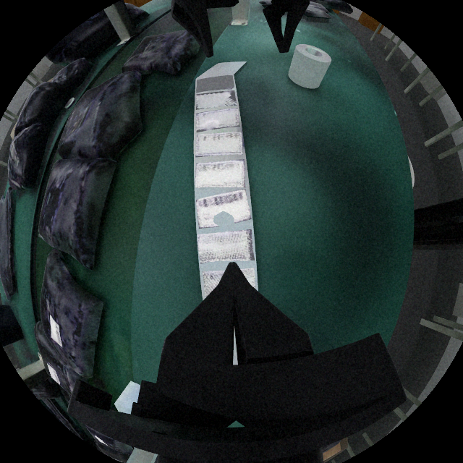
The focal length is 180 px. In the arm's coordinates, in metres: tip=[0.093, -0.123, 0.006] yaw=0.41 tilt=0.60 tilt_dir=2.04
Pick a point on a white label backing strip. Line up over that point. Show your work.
White label backing strip: at (228, 225)
Going straight down, the gripper lands at: (234, 259)
Gap right in the image: about -0.005 m
Gap up in the image: about 0.036 m
Image right, in the arm's axes = (cos(yaw), sin(yaw)) = (cos(0.41), sin(0.41)) = (0.917, 0.399)
Image up, in the arm's axes = (-sin(yaw), cos(yaw)) = (-0.399, 0.917)
Move = gap right * image right + gap up * image up = -0.005 * (0.917, 0.399) + 0.036 * (-0.399, 0.917) = (-0.019, 0.031) m
Goal = tip + move = (0.093, -0.123) + (-0.019, 0.031) = (0.074, -0.092) m
Length of the move = sqrt((-0.019)^2 + 0.031^2) = 0.036 m
Lined up already (within 0.02 m)? 0.036 >= 0.02, so no
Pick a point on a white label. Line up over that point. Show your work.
White label: at (227, 244)
Going straight down, the gripper lands at: (234, 259)
Gap right in the image: about -0.006 m
Gap up in the image: about 0.016 m
Image right, in the arm's axes = (cos(yaw), sin(yaw)) = (cos(0.41), sin(0.41)) = (0.917, 0.399)
Image up, in the arm's axes = (-sin(yaw), cos(yaw)) = (-0.399, 0.917)
Move = gap right * image right + gap up * image up = -0.006 * (0.917, 0.399) + 0.016 * (-0.399, 0.917) = (-0.012, 0.012) m
Goal = tip + move = (0.093, -0.123) + (-0.012, 0.012) = (0.081, -0.111) m
Length of the move = sqrt((-0.012)^2 + 0.012^2) = 0.017 m
Lined up already (within 0.02 m)? 0.017 < 0.02, so yes
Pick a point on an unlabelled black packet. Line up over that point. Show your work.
Unlabelled black packet: at (75, 219)
Going straight down, the gripper lands at: (234, 259)
Gap right in the image: about -0.222 m
Gap up in the image: about 0.052 m
Image right, in the arm's axes = (cos(yaw), sin(yaw)) = (cos(0.41), sin(0.41)) = (0.917, 0.399)
Image up, in the arm's axes = (-sin(yaw), cos(yaw)) = (-0.399, 0.917)
Move = gap right * image right + gap up * image up = -0.222 * (0.917, 0.399) + 0.052 * (-0.399, 0.917) = (-0.224, -0.041) m
Goal = tip + move = (0.093, -0.123) + (-0.224, -0.041) = (-0.131, -0.164) m
Length of the move = sqrt((-0.224)^2 + (-0.041)^2) = 0.228 m
Lined up already (within 0.02 m)? 0.228 >= 0.02, so no
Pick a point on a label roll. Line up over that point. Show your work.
Label roll: at (313, 60)
Going straight down, the gripper lands at: (234, 259)
Gap right in the image: about 0.122 m
Gap up in the image: about 0.263 m
Image right, in the arm's axes = (cos(yaw), sin(yaw)) = (cos(0.41), sin(0.41)) = (0.917, 0.399)
Image up, in the arm's axes = (-sin(yaw), cos(yaw)) = (-0.399, 0.917)
Move = gap right * image right + gap up * image up = 0.122 * (0.917, 0.399) + 0.263 * (-0.399, 0.917) = (0.007, 0.290) m
Goal = tip + move = (0.093, -0.123) + (0.007, 0.290) = (0.100, 0.167) m
Length of the move = sqrt(0.007^2 + 0.290^2) = 0.290 m
Lined up already (within 0.02 m)? 0.290 >= 0.02, so no
